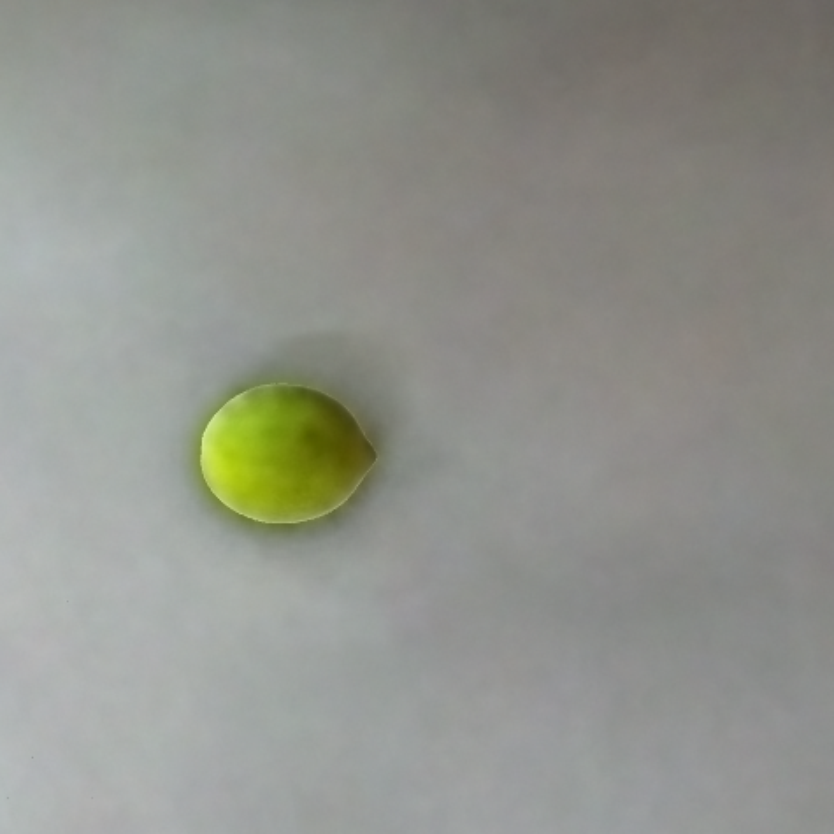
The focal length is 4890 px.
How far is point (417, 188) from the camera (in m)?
1.942
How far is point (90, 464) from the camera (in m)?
1.921
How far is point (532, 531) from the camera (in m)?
1.906
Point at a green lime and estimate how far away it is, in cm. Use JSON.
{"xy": [323, 448], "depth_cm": 186.5}
